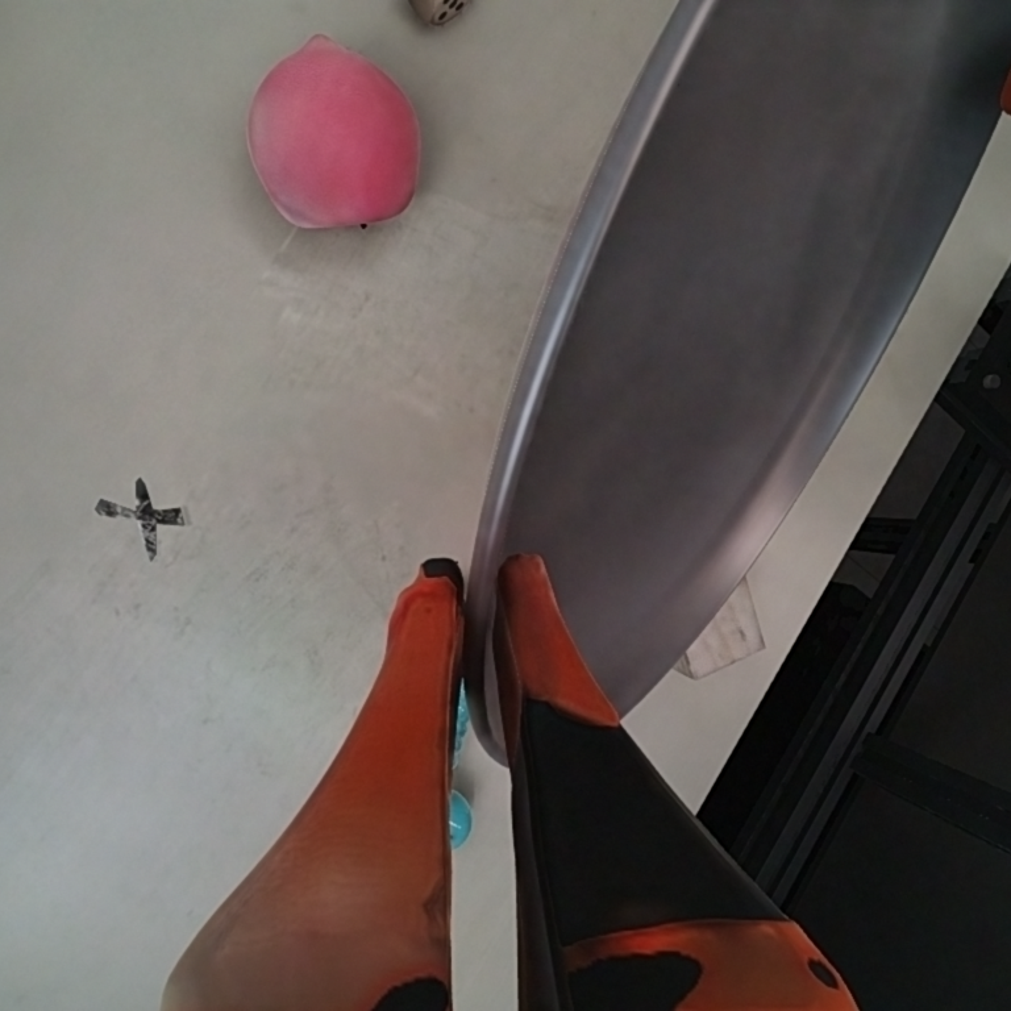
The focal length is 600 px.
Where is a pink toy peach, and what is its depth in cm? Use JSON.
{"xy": [308, 155], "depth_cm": 25.1}
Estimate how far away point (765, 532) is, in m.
0.276
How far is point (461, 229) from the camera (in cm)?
33.9
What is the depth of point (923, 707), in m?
0.441
